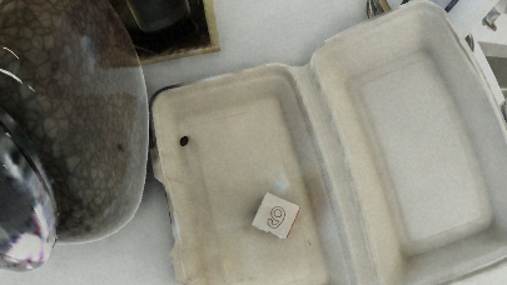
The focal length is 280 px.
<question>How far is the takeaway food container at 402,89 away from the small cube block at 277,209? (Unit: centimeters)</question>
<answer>17.5 cm</answer>
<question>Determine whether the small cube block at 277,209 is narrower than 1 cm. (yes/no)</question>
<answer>no</answer>
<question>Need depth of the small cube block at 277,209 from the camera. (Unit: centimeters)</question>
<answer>22.1 cm</answer>
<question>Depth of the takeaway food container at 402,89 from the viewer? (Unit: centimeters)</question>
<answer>24.4 cm</answer>
